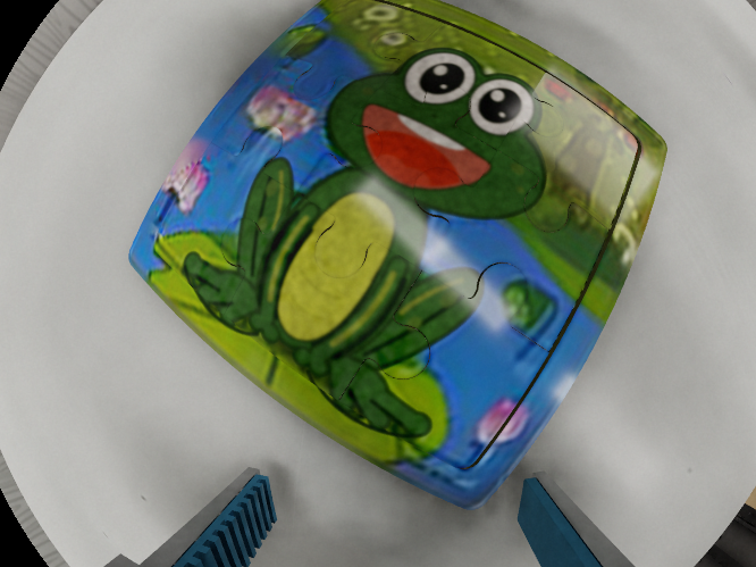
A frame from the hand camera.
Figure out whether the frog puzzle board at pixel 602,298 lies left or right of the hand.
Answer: Right
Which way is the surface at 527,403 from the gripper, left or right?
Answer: Right
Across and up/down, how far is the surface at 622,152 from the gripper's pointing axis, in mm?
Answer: Right by 77 mm, up by 106 mm
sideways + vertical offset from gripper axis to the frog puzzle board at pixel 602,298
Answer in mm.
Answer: Right by 61 mm, up by 57 mm
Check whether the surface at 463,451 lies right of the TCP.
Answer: Yes
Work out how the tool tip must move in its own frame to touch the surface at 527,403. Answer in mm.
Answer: Right by 37 mm, up by 27 mm, forward by 8 mm
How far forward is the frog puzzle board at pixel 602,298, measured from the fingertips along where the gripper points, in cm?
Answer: 0.8 cm
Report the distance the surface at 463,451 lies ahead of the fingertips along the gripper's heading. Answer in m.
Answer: 0.008 m
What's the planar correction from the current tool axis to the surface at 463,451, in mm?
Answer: Right by 19 mm, up by 14 mm
